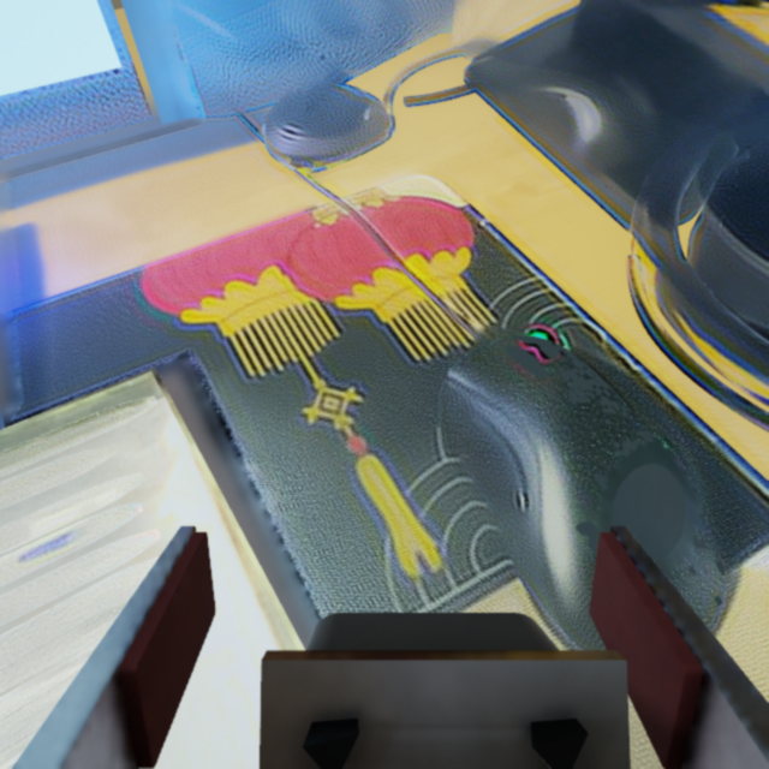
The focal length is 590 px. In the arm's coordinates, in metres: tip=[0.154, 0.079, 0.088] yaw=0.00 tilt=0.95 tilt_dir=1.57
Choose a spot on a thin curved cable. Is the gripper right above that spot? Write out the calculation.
Thin curved cable: at (401, 73)
Where the gripper would land: (399, 633)
Offset right in the image ~ 0.008 m
Offset up in the image ~ 0.354 m
Image right, in the arm's axes = (cos(yaw), sin(yaw)) = (cos(0.00), sin(0.00)) = (1.000, 0.000)
Image up, in the arm's axes = (-sin(yaw), cos(yaw)) = (0.000, 1.000)
Move = offset right * image right + offset up * image up = 0.008 * (1.000, 0.000) + 0.354 * (0.000, 1.000) = (0.008, 0.354) m
Goal = tip + move = (0.154, 0.079) + (0.008, 0.354) = (0.162, 0.433) m
Length of the move = sqrt(0.008**2 + 0.354**2) = 0.354 m
Lined up (within 0.02 m)? 0.354 >= 0.02, so no
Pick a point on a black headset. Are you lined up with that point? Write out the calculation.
Black headset: at (733, 335)
Where the gripper would land: (399, 633)
Offset right in the image ~ 0.137 m
Offset up in the image ~ 0.110 m
Image right, in the arm's axes = (cos(yaw), sin(yaw)) = (cos(0.00), sin(0.00)) = (1.000, 0.000)
Image up, in the arm's axes = (-sin(yaw), cos(yaw)) = (0.000, 1.000)
Move = offset right * image right + offset up * image up = 0.137 * (1.000, 0.000) + 0.110 * (0.000, 1.000) = (0.137, 0.110) m
Goal = tip + move = (0.154, 0.079) + (0.137, 0.110) = (0.291, 0.189) m
Length of the move = sqrt(0.137**2 + 0.110**2) = 0.176 m
Lined up (within 0.02 m)? 0.176 >= 0.02, so no
